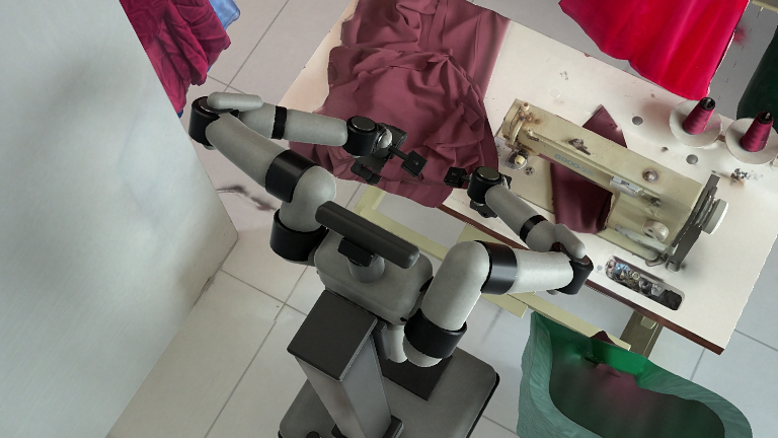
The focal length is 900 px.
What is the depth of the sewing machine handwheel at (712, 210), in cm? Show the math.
Physical size ~ 7.6 cm
Edge pixels: (702, 231), (718, 198)
Size in pixels = sqrt((718 - 702)**2 + (231 - 198)**2) = 37 px
Distance from the camera = focal length * physical size / size in pixels = 900 * 7.6 / 37 = 184.9 cm
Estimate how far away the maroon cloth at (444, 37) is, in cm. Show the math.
Physical size ~ 39.5 cm
Edge pixels: (357, 4), (497, 58)
Size in pixels = sqrt((497 - 357)**2 + (58 - 4)**2) = 150 px
Distance from the camera = focal length * physical size / size in pixels = 900 * 39.5 / 150 = 237.0 cm
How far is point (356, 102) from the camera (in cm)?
219.1
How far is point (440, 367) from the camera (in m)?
2.54
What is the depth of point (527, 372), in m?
2.42
